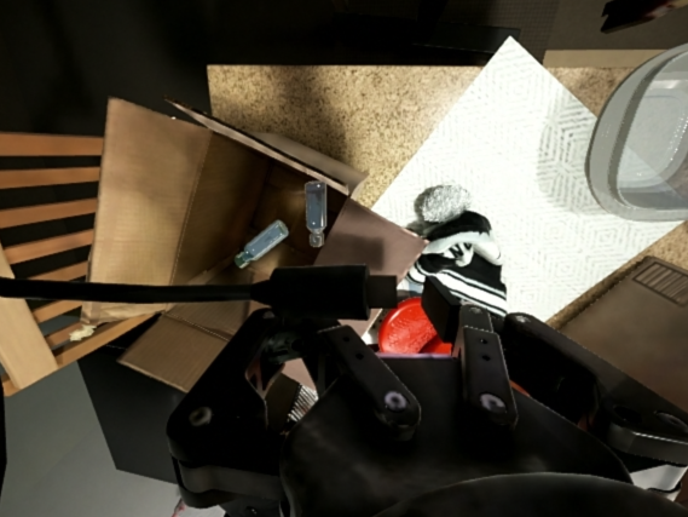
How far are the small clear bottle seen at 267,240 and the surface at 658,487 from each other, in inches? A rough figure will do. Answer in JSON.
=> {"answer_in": 18}
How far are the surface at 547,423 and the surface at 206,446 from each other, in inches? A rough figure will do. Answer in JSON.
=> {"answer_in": 3}
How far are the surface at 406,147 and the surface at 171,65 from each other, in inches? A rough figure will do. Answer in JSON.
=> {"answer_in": 54}
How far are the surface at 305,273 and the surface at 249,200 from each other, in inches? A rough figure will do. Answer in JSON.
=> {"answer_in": 16}
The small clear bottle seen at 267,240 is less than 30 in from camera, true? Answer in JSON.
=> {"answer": true}
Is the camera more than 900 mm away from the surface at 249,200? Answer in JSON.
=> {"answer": false}
